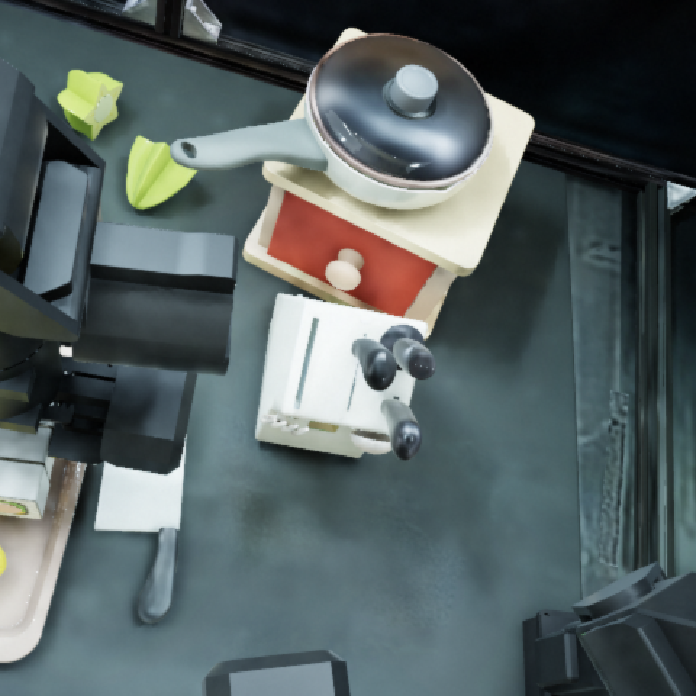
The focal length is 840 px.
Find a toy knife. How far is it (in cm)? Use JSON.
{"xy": [411, 431], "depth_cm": 41.1}
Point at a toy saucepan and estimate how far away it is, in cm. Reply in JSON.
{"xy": [302, 151], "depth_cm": 49.6}
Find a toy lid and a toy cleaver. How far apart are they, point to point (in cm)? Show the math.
Toy lid: at (379, 92), depth: about 50.9 cm
Toy cleaver: at (132, 508), depth: about 52.0 cm
Offset across the image: about 29.6 cm
Depth offset = 52.0 - 50.9 = 1.1 cm
Total distance = sqrt(offset across the image^2 + depth offset^2) = sqrt(29.6^2 + 1.1^2) = 29.6 cm
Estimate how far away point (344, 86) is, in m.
0.505
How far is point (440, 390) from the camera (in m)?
0.609
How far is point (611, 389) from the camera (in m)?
0.642
